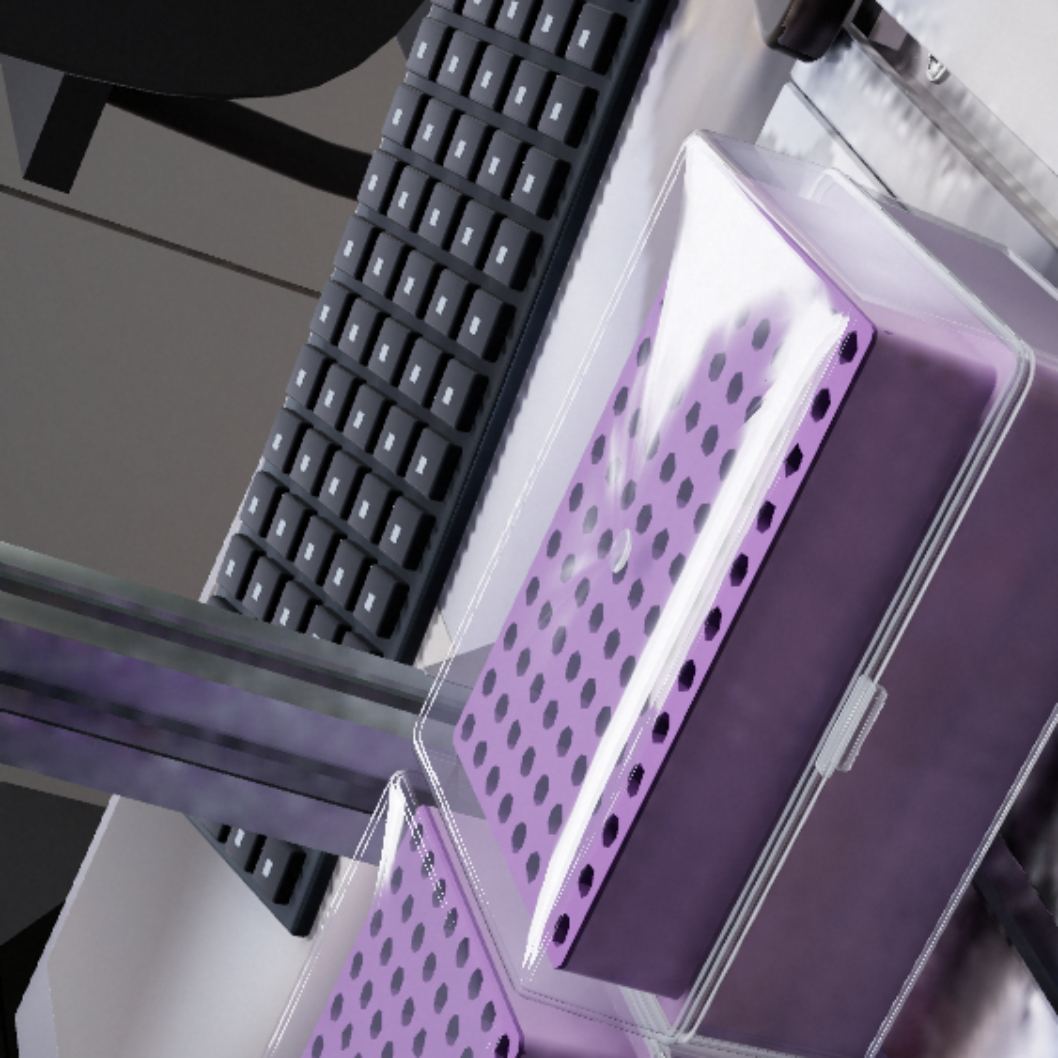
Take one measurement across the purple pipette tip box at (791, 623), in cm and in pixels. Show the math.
True size ≈ 13.5 cm
Opposite edges: (607, 1023), (973, 231)
Apparent size = √((973 − 607)² + (1023 − 231)²) = 872 px
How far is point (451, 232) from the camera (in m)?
0.719
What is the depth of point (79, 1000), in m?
0.885
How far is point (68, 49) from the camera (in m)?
1.319
